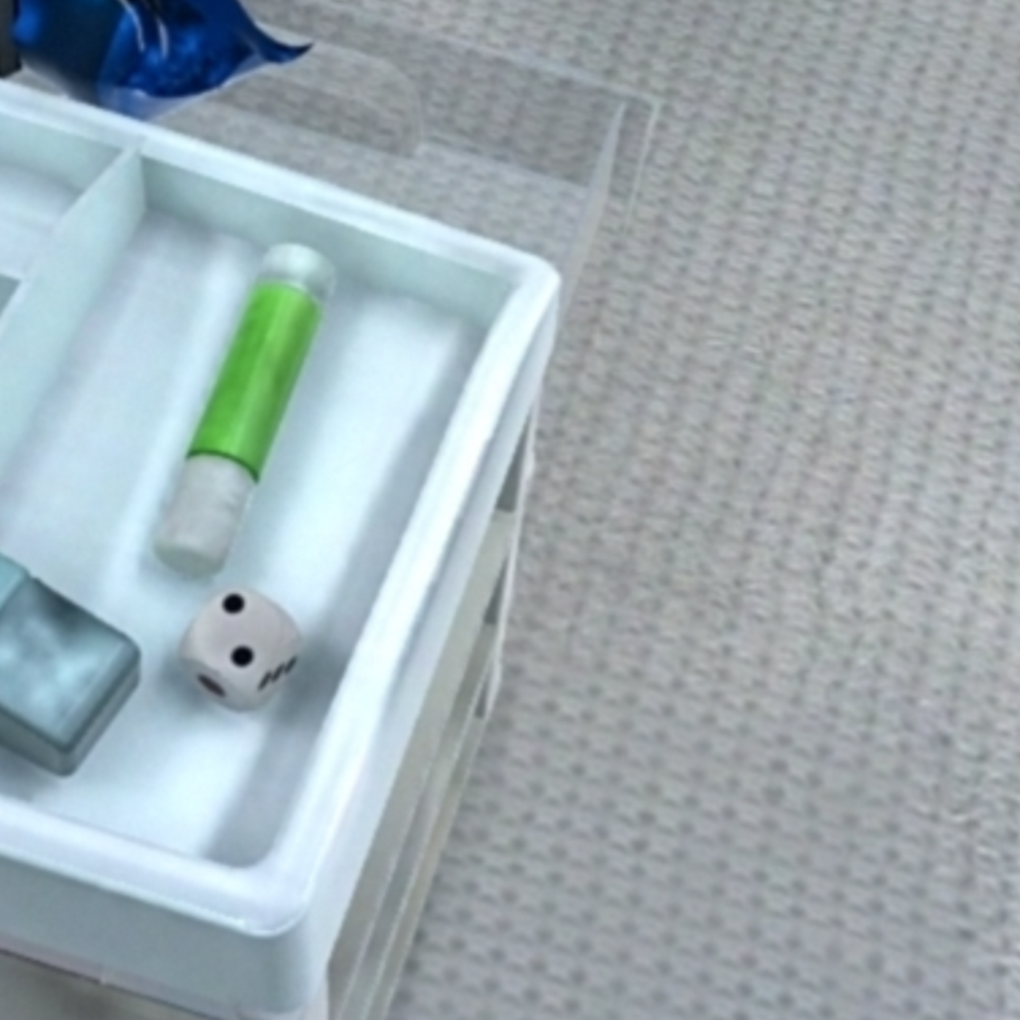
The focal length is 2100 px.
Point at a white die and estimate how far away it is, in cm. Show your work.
Location: (248, 674)
Edge pixels: (206, 697), (271, 600)
Span in the image = sqrt((271 - 206)^2 + (697 - 600)^2) = 117 px
Physical span ≈ 2.2 cm
Distance from the camera = focal length * physical span / span in the image = 2100 * 2.2 / 117 = 39.5 cm
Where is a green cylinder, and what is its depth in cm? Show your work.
Location: (229, 484)
Edge pixels: (181, 574), (308, 247)
Span in the image = sqrt((308 - 181)^2 + (574 - 247)^2) = 351 px
Physical span ≈ 7.1 cm
Distance from the camera = focal length * physical span / span in the image = 2100 * 7.1 / 351 = 42.5 cm
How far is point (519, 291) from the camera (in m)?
0.41
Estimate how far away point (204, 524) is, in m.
0.39
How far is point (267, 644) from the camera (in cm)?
37.4
